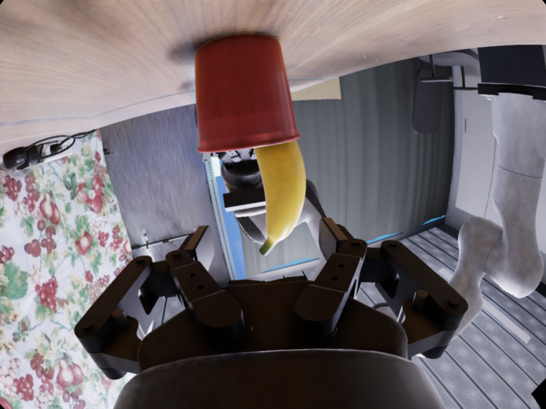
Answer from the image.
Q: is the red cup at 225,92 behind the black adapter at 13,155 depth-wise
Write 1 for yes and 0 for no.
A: 0
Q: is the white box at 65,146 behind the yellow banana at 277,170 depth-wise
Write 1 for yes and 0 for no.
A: 1
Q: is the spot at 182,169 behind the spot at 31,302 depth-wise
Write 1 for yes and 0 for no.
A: 1
